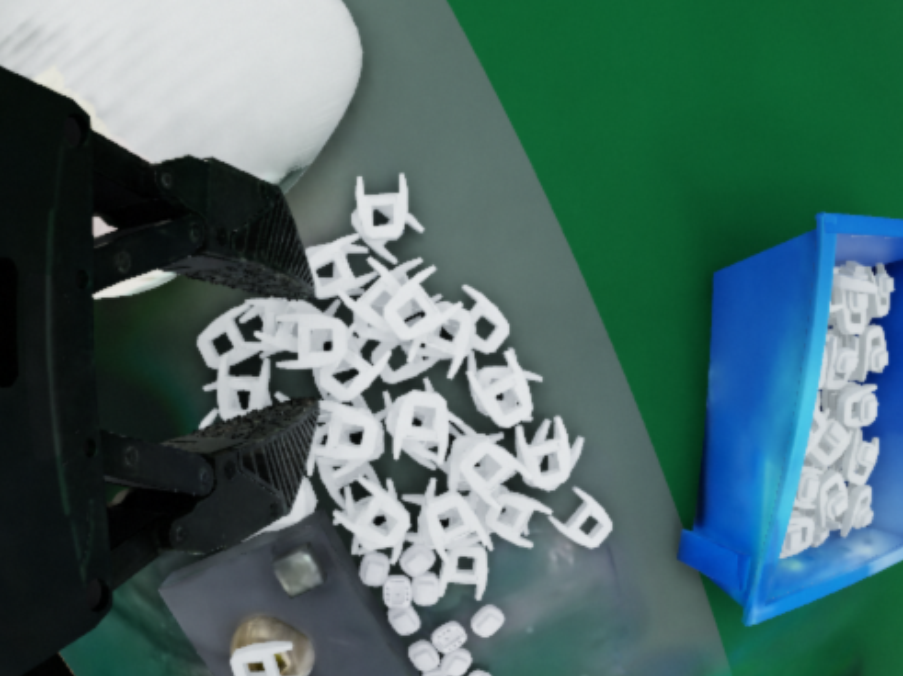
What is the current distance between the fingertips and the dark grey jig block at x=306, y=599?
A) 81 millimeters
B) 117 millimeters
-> B
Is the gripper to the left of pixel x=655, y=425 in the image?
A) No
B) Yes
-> B
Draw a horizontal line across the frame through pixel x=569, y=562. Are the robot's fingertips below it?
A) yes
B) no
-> B
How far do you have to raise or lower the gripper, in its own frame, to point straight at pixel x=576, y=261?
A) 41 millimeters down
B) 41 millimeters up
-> B
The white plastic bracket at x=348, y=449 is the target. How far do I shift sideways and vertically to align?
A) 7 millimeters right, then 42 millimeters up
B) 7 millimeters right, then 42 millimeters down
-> B
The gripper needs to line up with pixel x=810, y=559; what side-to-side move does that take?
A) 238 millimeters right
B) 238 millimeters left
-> A
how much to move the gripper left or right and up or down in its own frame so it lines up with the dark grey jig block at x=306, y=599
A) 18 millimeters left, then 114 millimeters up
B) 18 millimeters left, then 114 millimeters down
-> B
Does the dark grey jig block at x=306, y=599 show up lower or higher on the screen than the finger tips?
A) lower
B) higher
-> A
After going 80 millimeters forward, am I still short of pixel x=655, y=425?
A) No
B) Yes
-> B
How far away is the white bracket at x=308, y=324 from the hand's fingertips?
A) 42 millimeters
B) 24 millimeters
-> B
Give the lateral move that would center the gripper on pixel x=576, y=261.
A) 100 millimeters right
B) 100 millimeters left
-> A
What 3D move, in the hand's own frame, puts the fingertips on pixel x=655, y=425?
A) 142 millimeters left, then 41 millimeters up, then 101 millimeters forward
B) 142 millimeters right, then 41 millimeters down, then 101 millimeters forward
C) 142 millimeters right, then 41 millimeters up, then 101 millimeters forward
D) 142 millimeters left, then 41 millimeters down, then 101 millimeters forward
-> B
